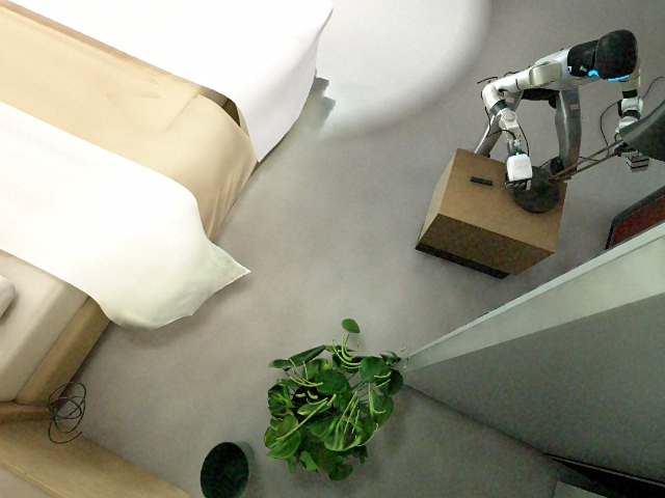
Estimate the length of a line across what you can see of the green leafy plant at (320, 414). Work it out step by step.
True size ~ 45.6 cm
Opposite edges: (301, 466), (346, 347)
Apparent size = sqrt((346 - 301)**2 + (466 - 347)**2) = 127 px
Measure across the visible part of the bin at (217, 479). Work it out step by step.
True size ~ 18.5 cm
Opposite edges: (201, 469), (252, 469)
Apparent size = 252 - 201 = 51 px
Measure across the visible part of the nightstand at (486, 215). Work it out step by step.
True size ~ 52.3 cm
Opposite edges: (432, 198), (556, 238)
Apparent size = sqrt((556 - 432)**2 + (238 - 198)**2) = 130 px
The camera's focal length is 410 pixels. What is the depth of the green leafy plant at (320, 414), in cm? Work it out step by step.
Depth = focal length * true size / apparent size = 410 * 45.6 / 127 = 147.2 cm
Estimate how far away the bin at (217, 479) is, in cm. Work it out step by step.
Depth = focal length * true size / apparent size = 410 * 18.5 / 51 = 148.7 cm
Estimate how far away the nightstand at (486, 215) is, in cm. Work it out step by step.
Depth = focal length * true size / apparent size = 410 * 52.3 / 130 = 164.9 cm
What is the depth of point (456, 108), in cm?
237.5
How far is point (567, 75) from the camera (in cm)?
144.4
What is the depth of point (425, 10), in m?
2.62
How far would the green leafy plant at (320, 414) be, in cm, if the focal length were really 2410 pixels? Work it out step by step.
Depth = focal length * true size / apparent size = 2410 * 45.6 / 127 = 865.3 cm
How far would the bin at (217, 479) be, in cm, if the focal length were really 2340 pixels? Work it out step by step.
Depth = focal length * true size / apparent size = 2340 * 18.5 / 51 = 848.8 cm
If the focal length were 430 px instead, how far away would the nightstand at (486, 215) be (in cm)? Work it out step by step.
Depth = focal length * true size / apparent size = 430 * 52.3 / 130 = 173.0 cm
